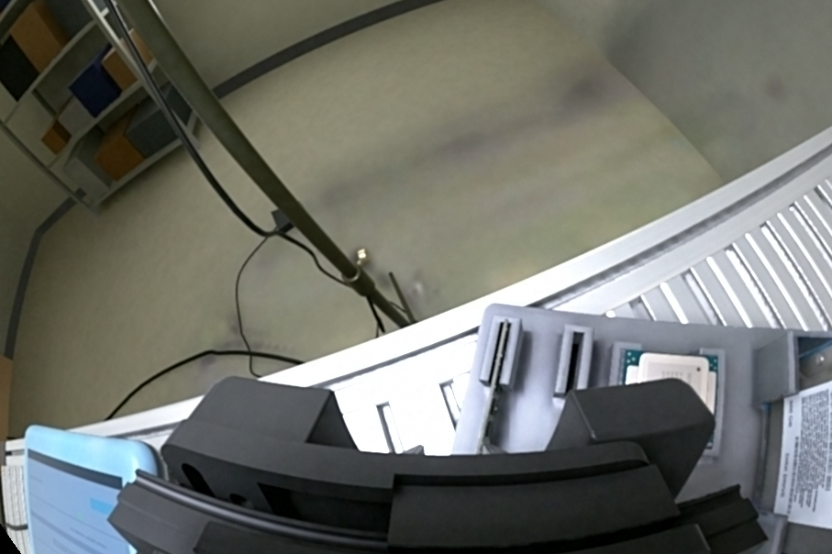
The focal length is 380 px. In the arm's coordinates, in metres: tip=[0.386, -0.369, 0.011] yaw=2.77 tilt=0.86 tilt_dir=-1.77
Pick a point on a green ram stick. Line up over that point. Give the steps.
Green ram stick: at (503, 343)
Where the gripper would land: (469, 449)
Offset right in the picture ~ 0.021 m
Offset up in the picture ~ 0.049 m
Picture right, in the arm's axes = (cos(yaw), sin(yaw)) = (cos(2.77), sin(2.77)) = (-0.932, 0.363)
Picture up, in the arm's axes = (-sin(yaw), cos(yaw)) = (-0.363, -0.932)
Move = offset right * picture right + offset up * picture up = 0.021 * (-0.932, 0.363) + 0.049 * (-0.363, -0.932) = (-0.037, -0.038) m
Goal = tip + move = (0.386, -0.369) + (-0.037, -0.038) = (0.349, -0.407) m
Distance to move = sqrt((-0.037)**2 + (-0.038)**2) = 0.053 m
Lined up before the move (within 0.02 m)? 0.053 >= 0.02, so no
